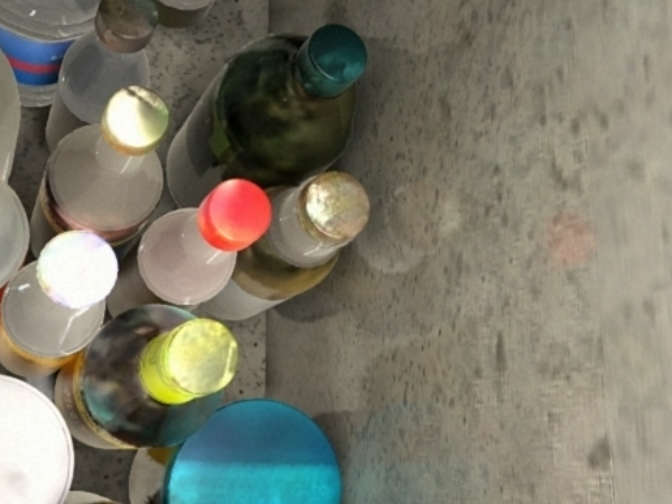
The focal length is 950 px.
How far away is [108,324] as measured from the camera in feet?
1.519

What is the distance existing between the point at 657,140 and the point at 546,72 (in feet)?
0.233

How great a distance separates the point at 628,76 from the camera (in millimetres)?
299

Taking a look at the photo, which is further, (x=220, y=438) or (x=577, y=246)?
(x=220, y=438)

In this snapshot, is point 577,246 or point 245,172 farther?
point 245,172

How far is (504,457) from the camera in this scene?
0.357 metres

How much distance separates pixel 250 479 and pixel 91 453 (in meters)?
0.161

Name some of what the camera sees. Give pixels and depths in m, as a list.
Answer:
- dark bottle (113,390): 0.439 m

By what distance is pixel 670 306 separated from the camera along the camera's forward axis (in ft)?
0.904

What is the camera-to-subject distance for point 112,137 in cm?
40.0

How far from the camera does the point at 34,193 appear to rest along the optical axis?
2.054ft

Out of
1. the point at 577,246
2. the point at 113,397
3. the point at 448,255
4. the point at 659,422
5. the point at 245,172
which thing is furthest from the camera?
the point at 245,172

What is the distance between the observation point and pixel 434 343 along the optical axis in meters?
0.418

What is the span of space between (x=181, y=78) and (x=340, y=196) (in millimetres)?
256

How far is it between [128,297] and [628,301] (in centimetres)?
33.7

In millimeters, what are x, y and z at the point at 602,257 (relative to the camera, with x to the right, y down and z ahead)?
(87, 2, 307)

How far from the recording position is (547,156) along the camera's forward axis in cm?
34.1

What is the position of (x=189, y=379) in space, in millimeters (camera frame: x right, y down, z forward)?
(-57, 50, 374)
